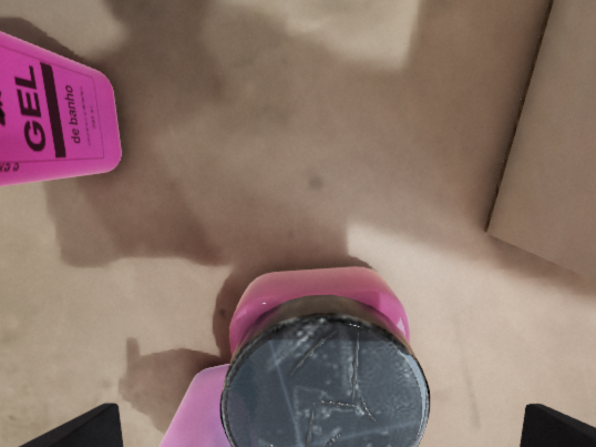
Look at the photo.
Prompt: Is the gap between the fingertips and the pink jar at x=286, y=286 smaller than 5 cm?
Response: no

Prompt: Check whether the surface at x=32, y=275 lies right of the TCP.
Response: no

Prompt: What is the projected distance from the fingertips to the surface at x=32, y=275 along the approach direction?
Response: 12.8 cm

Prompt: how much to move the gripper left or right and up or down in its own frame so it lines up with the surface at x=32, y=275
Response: left: 16.7 cm, then down: 1.5 cm

